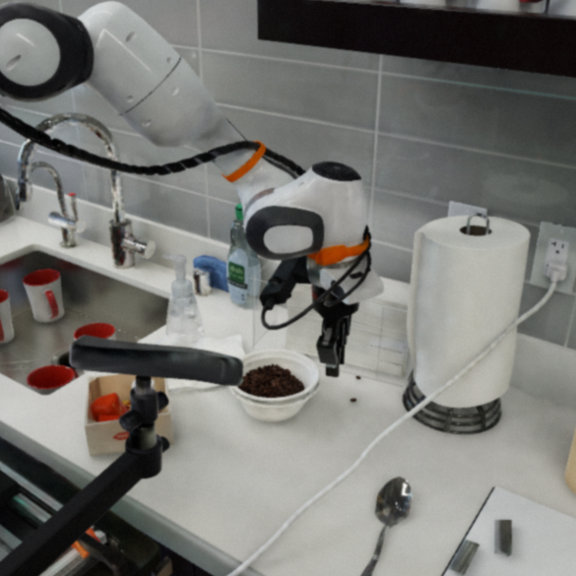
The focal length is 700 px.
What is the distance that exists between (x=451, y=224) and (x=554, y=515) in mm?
451

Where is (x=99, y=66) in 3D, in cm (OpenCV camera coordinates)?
(-22.2, -26.1, 82.3)

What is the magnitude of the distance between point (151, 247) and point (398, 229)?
0.62 meters

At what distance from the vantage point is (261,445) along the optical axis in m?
1.11

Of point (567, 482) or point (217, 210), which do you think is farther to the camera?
point (217, 210)

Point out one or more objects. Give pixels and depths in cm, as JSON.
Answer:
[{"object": "white mug", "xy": [47, 286], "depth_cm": 172.3}, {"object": "white cable", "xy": [557, 275], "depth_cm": 111.1}, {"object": "faucet", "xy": [63, 118], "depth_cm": 143.6}]

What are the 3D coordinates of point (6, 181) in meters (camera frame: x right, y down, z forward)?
(-0.777, -0.293, 1.926)

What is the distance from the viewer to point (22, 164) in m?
1.41

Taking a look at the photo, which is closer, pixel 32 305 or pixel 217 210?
pixel 217 210

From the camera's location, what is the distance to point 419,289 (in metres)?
1.09

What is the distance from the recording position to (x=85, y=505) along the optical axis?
646 mm

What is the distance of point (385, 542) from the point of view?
0.93m

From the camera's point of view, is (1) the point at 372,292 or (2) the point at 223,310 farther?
(2) the point at 223,310

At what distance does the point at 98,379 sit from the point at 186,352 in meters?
0.55

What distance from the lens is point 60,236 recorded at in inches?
72.12

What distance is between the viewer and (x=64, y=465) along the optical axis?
108.8cm

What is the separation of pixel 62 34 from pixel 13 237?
1.18 m

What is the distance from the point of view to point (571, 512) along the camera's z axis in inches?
38.66
